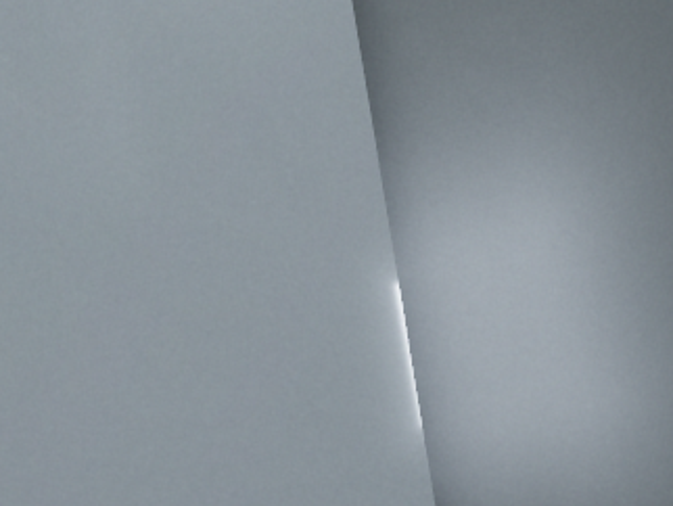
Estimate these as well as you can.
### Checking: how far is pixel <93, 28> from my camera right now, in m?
0.184

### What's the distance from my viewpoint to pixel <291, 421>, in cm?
12.7

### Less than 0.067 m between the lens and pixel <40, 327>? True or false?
false

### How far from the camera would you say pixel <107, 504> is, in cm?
12.4

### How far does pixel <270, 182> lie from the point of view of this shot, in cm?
15.2

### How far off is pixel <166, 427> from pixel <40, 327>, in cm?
2.8

